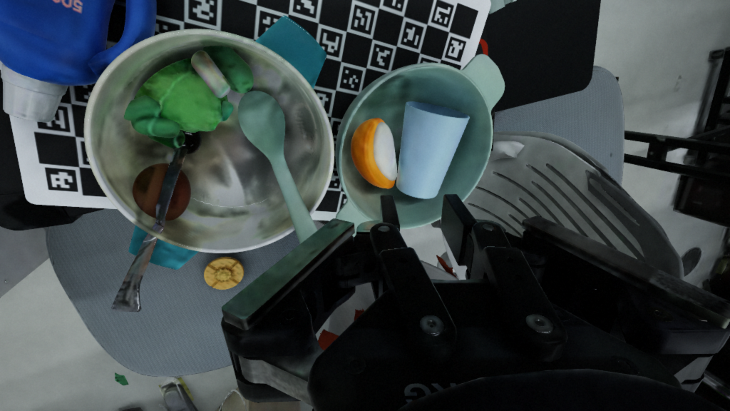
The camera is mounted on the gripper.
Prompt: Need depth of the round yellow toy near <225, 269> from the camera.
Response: Maybe 616 millimeters.

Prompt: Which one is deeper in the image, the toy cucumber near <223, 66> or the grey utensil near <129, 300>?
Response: The toy cucumber is deeper.

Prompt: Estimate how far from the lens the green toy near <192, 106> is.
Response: The green toy near <192, 106> sits about 178 millimeters away.

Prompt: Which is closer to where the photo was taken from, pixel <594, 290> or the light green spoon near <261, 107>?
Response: That's pixel <594, 290>.

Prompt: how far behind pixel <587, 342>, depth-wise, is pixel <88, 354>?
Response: Close to 1011 millimeters.

